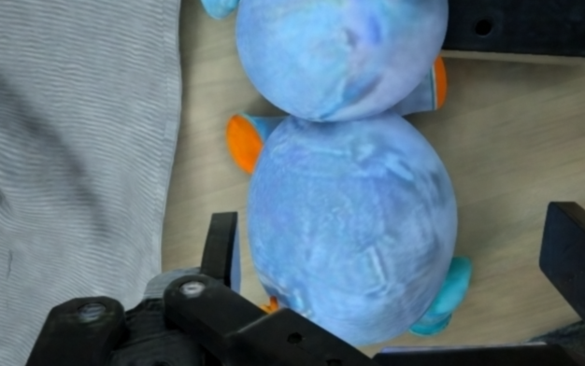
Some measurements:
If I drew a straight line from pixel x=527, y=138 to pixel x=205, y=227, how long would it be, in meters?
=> 0.220 m
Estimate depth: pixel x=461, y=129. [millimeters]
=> 371 mm
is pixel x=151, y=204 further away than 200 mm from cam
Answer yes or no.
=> yes
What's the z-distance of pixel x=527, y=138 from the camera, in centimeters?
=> 37.5 cm
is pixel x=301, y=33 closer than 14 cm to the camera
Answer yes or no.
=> no
